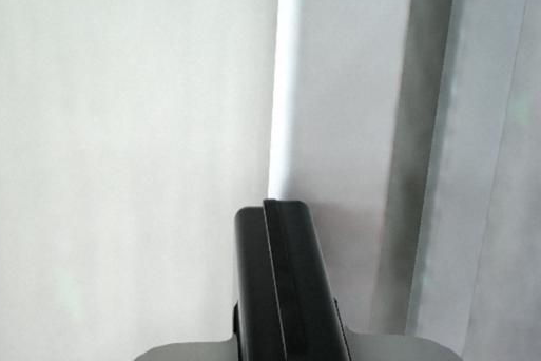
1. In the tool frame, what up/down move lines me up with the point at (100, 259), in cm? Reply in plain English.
The gripper's vertical error to the point at (100, 259), expressed in its own frame, is 1.8 centimeters down.
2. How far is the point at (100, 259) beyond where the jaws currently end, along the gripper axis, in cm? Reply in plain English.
The approach-axis offset between the TCP and the point at (100, 259) is 3.2 centimeters.
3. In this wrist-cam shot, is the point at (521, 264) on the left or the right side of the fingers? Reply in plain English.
Relative to my fingers, the point at (521, 264) is on my right.
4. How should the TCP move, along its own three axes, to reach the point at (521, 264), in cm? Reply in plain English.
The TCP reaches the point at (521, 264) after a tool-frame translation of 9.6 centimeters right, 8.0 centimeters down and 13.0 centimeters forward.
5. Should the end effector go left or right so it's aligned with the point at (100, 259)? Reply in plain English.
To grasp the point at (100, 259), the jaws have to slide left.
